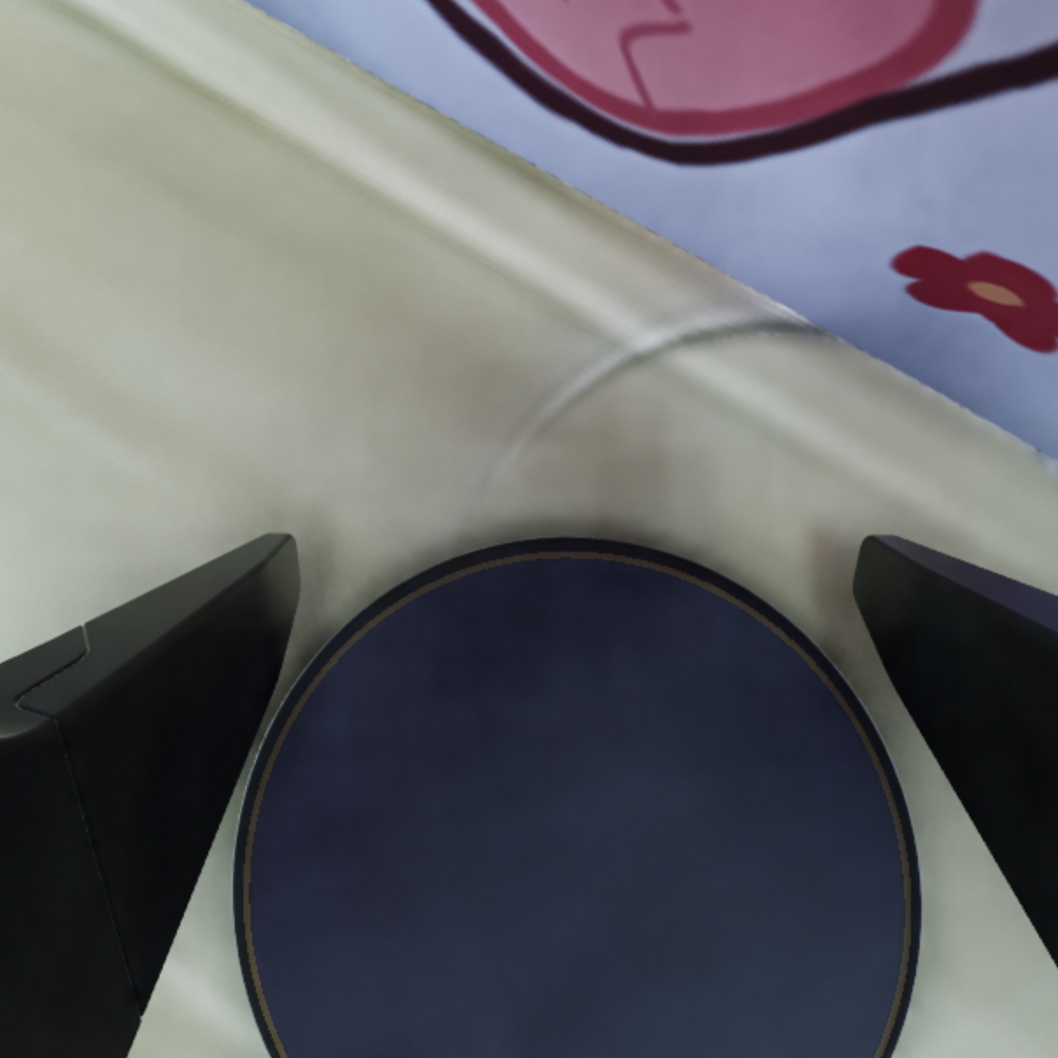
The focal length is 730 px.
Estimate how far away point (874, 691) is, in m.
0.125
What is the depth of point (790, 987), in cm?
11.5
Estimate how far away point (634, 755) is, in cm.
12.0
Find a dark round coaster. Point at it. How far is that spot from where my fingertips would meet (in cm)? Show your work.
Where the fingertips would meet: at (576, 567), depth: about 11.0 cm
Dark round coaster: at (515, 888), depth: about 11.8 cm
Ahead = object depth - fingertip depth = 11.8 - 11.0 = 0.8 cm
Right of the fingertips: about -0.9 cm
Down from the fingertips: about 5.3 cm
Distance = sqrt(ahead^2 + right^2 + down^2) = sqrt(0.8^2 + (-0.9)^2 + 5.3^2) = 5.4 cm
